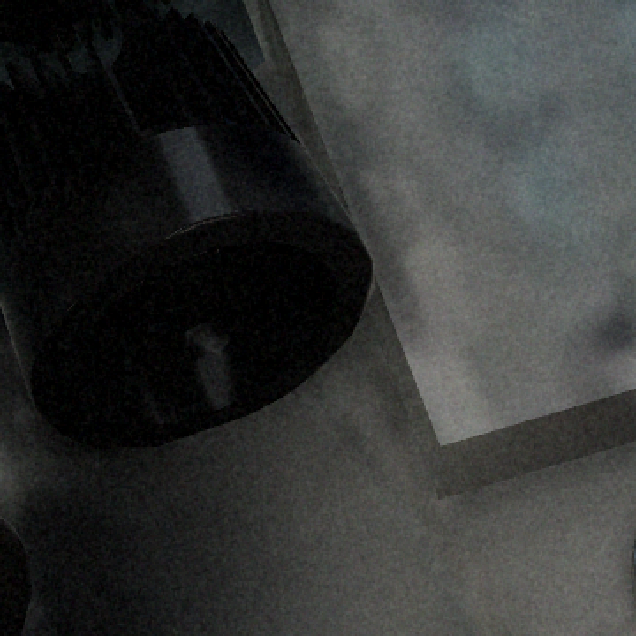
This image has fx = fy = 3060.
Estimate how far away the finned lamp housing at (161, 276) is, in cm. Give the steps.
Physical size ≈ 7.2 cm
Edge pixels: (12, 61), (254, 411)
Size in the image = √((254 − 12)² + (411 − 61)²) = 426 px
Distance from the camera = focal length × physical size / size in the image = 3060 × 7.2 / 426 = 51.7 cm
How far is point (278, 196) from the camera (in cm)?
48.3
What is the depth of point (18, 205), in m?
0.497
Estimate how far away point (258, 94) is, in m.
0.506
